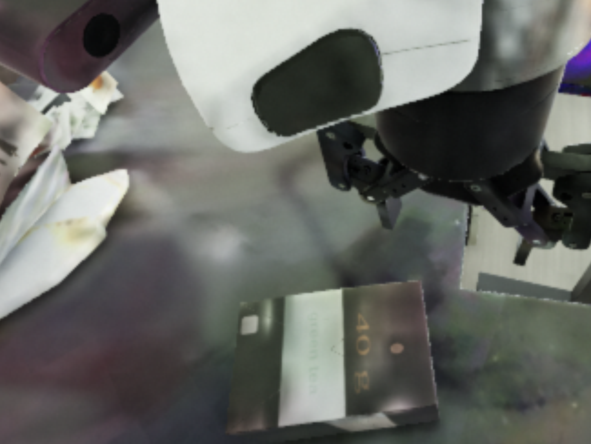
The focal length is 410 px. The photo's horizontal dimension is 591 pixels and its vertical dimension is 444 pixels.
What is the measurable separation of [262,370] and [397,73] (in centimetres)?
23.1

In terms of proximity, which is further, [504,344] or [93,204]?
[93,204]

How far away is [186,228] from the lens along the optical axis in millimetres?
482

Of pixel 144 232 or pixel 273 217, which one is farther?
pixel 144 232

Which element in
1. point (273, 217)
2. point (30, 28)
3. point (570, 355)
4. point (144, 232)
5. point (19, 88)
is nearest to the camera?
point (30, 28)

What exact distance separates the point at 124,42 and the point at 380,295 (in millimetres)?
195

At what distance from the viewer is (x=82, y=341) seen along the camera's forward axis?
1.474 ft

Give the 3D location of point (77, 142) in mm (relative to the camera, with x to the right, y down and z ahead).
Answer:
(-234, -95, 604)

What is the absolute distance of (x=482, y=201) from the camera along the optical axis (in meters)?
0.183

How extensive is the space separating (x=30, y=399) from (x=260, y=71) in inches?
17.13

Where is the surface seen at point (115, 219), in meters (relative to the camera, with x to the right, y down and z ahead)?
(-0.168, -0.002, 0.518)

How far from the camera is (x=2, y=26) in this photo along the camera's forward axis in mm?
169

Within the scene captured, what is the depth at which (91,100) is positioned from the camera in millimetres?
603

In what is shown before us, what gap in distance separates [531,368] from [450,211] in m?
0.165

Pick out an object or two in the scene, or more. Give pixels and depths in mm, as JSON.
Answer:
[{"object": "dark box", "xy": [306, 390], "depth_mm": 266}]

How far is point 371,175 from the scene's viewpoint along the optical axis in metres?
0.243

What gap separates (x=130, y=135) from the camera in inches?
23.03

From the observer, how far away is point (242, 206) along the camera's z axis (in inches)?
18.67
